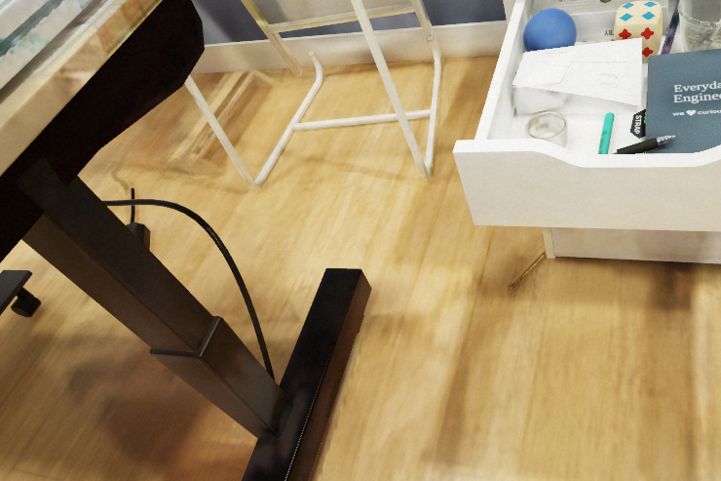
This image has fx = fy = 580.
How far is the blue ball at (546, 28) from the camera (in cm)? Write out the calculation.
Real size ≈ 6.3 cm
Endpoints: (523, 31), (575, 25)
Apparent size = √((575 - 523)² + (31 - 25)²) = 52 px
Distance from the camera = focal length · real size / apparent size = 580 · 6.3 / 52 = 70.3 cm
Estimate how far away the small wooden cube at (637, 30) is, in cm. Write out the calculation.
Real size ≈ 5.4 cm
Endpoints: (613, 30), (662, 30)
Apparent size = 662 - 613 = 49 px
Distance from the camera = focal length · real size / apparent size = 580 · 5.4 / 49 = 63.9 cm
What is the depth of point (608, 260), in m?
1.134
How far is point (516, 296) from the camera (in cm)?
113.0
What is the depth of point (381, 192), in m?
1.416
